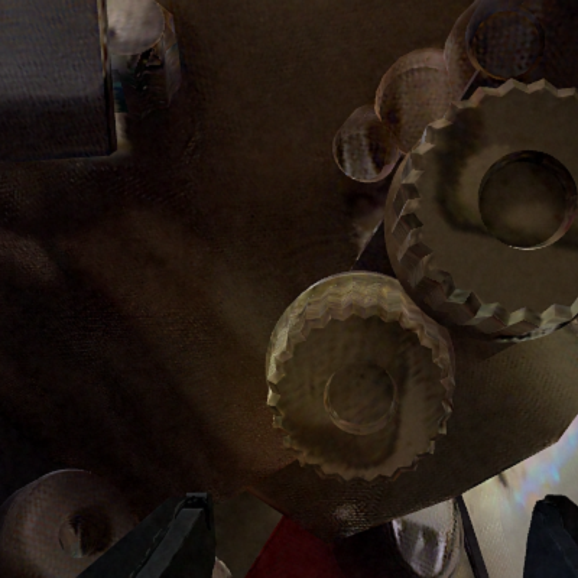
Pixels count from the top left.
**Straight-line distance, gripper fingertips to the tan ridged knob at (370, 369)?**
2.2 cm

**Straight-line distance, gripper fingertips to point (348, 516)?**
15.2 cm

**Straight-line distance, gripper fingertips to point (22, 412)?**
16.5 cm

**Straight-line distance, gripper fingertips to point (185, 9)?**
10.0 cm

